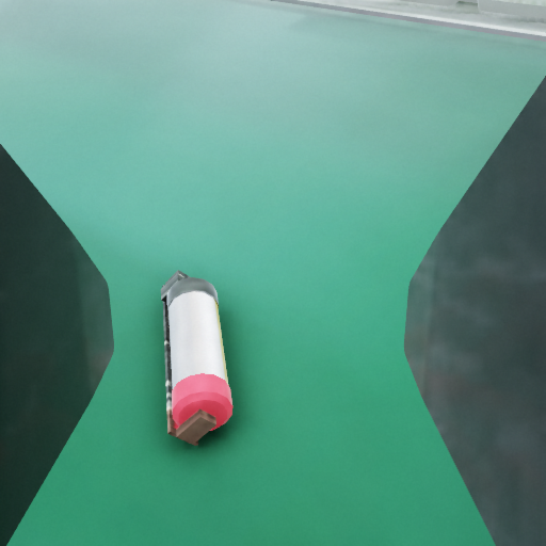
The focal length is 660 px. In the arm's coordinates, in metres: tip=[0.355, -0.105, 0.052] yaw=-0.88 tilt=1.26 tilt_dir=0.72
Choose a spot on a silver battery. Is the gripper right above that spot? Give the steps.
Silver battery: pixel (202, 336)
Where the gripper would land: below the picture
Error right in the picture ≈ -0.026 m
Error up in the picture ≈ 0.069 m
Picture right, in the arm's axes = (cos(yaw), sin(yaw)) = (cos(-0.88), sin(-0.88)) = (0.637, -0.771)
Picture up, in the arm's axes = (-sin(yaw), cos(yaw)) = (0.771, 0.637)
Move = error right × picture right + error up × picture up = -0.026 × (0.637, -0.771) + 0.069 × (0.771, 0.637) = (0.037, 0.064) m
New position = tip + move = (0.355, -0.105) + (0.037, 0.064) = (0.392, -0.041) m
Length of the move = √(0.037² + 0.064²) = 0.074 m
Lined up (within 0.02 m)? 0.074 ≥ 0.02, so no
